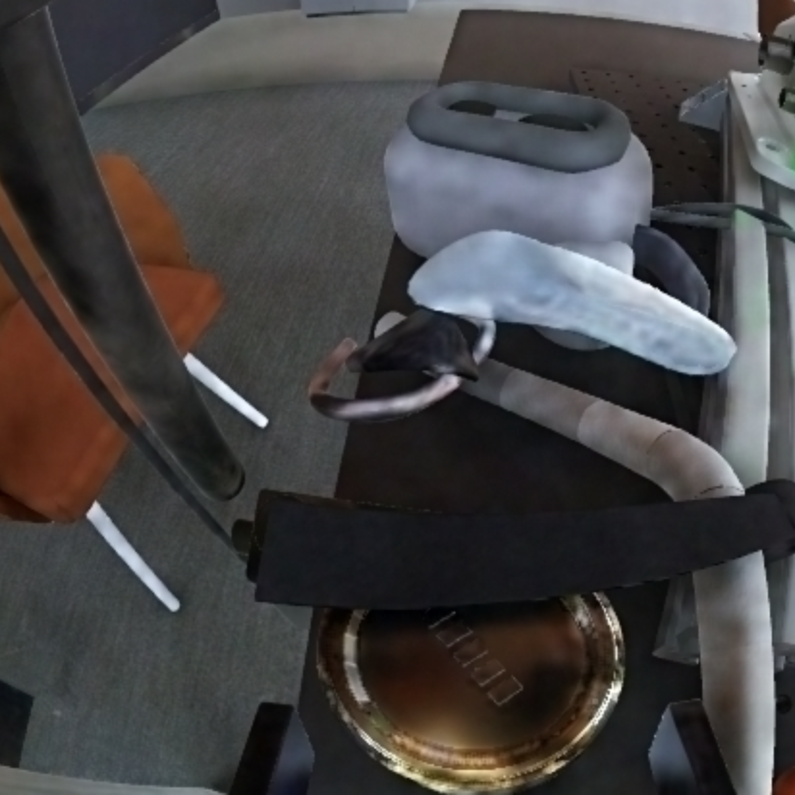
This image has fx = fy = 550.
[INFO] nearer to end effector the headset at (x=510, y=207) vs the point at (x=635, y=464): point at (x=635, y=464)
[INFO] the point at (x=736, y=151) left-right relation to gripper: right
[INFO] the point at (x=736, y=151) forward offset from the jaw tips along the gripper's pointing direction (cm): 23.9
